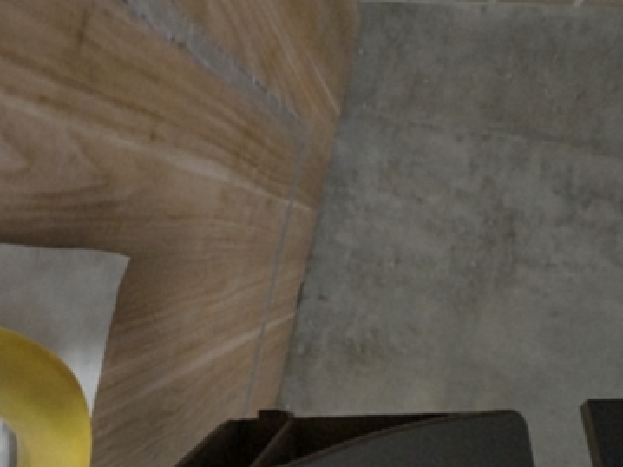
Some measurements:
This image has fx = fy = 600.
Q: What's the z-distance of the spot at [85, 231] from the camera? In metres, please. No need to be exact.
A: ~0.31m.
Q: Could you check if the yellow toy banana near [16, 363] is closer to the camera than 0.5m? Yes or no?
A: Yes.
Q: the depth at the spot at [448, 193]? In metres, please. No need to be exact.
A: ~1.00m.
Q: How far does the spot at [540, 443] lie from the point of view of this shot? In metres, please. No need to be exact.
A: ~0.97m.
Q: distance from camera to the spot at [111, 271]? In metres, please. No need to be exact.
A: ~0.35m.
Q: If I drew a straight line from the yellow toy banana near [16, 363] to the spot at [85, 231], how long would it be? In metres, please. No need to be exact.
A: ~0.10m.
